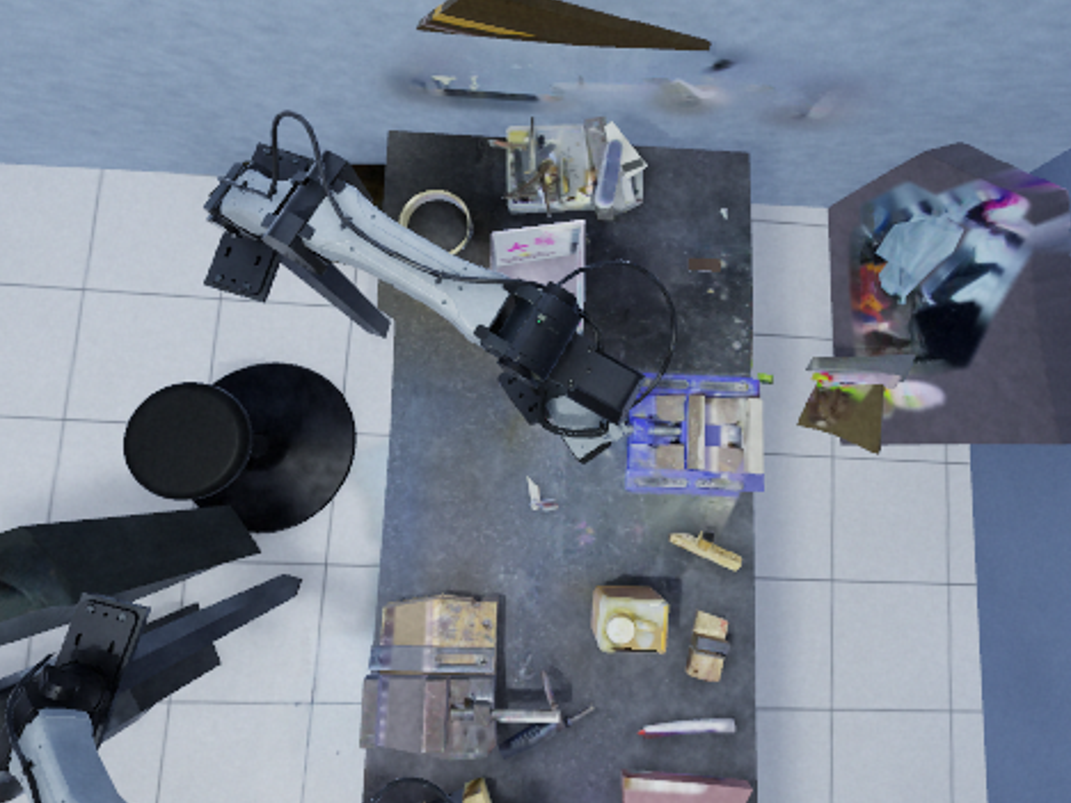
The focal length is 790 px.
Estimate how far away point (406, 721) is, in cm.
94.9
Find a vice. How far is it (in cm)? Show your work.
Position in the image: (403, 710)
Edge pixels: (361, 702), (493, 702)
Size in pixels = 493 - 361 = 132 px
Physical size: about 15.3 cm
Depth = focal length * physical size / size in pixels = 790 * 15.3 / 132 = 91.6 cm
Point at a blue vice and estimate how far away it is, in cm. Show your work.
Position in the image: (655, 456)
Edge pixels: (694, 489), (696, 375)
Size in pixels = sqrt((696 - 694)^2 + (489 - 375)^2) = 114 px
Physical size: about 15.8 cm
Depth = focal length * physical size / size in pixels = 790 * 15.8 / 114 = 109.5 cm
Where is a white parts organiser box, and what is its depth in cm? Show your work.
Position in the image: (570, 136)
Edge pixels: (548, 126), (552, 212)
Size in pixels = sqrt((552 - 548)^2 + (212 - 126)^2) = 86 px
Physical size: about 12.7 cm
Depth = focal length * physical size / size in pixels = 790 * 12.7 / 86 = 116.7 cm
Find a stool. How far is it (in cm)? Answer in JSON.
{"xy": [243, 438], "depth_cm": 140.2}
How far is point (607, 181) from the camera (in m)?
1.109
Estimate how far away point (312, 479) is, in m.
1.808
